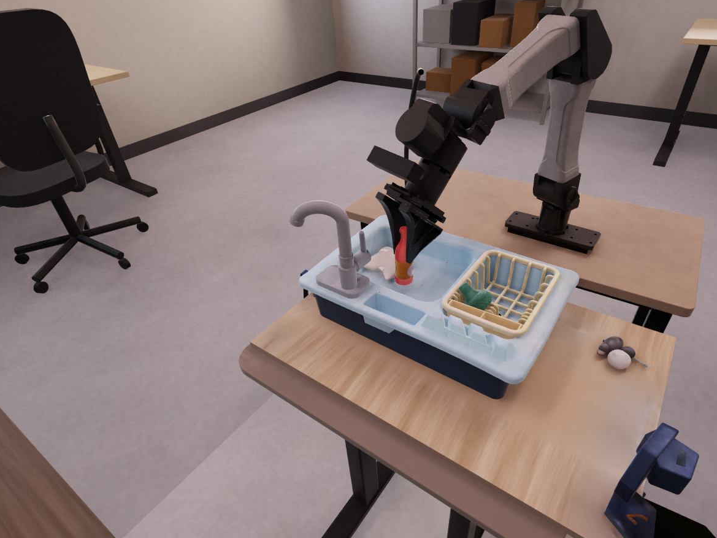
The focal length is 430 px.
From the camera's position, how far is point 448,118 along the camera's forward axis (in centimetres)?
63.7

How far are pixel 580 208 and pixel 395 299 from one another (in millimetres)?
678

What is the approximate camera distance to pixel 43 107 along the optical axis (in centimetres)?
178.0

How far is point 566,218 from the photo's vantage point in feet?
3.100

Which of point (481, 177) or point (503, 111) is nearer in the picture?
point (503, 111)

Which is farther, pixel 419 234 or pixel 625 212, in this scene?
pixel 625 212

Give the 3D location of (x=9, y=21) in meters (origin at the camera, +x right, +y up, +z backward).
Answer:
(-1.239, 0.879, -1.585)

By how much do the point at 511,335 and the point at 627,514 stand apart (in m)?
0.238

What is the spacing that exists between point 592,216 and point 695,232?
216 millimetres

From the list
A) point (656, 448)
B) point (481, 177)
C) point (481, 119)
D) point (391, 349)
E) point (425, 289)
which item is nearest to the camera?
point (656, 448)

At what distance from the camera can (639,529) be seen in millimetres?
464

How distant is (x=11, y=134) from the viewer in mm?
1714

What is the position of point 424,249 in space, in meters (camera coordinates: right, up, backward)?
(0.131, 0.038, -0.857)

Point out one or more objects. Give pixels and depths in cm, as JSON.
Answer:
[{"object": "blue clamp", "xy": [656, 455], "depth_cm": 46.4}, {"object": "red bottle", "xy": [405, 275], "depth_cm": 75.3}, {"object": "gray faucet spout", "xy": [327, 209], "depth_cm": 61.9}, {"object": "green toy broccoli", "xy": [475, 299], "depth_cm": 65.6}]

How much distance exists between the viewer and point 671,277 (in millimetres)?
853

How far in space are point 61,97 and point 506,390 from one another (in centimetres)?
207.5

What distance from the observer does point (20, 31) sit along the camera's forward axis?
1625 mm

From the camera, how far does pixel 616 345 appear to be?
662 mm
